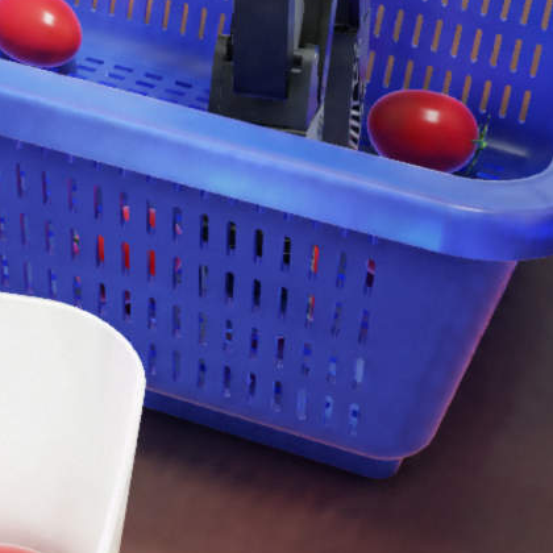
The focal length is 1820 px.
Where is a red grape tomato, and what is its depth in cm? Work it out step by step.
Position in the image: (423, 116)
Endpoints: (368, 114), (486, 144)
Size in the image = √((486 − 368)² + (144 − 114)²) = 122 px
Physical size ≈ 4.2 cm
Distance from the camera = focal length × physical size / size in the image = 1820 × 4.2 / 122 = 62.7 cm
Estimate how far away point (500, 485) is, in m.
0.516
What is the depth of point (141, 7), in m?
0.690
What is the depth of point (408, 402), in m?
0.479
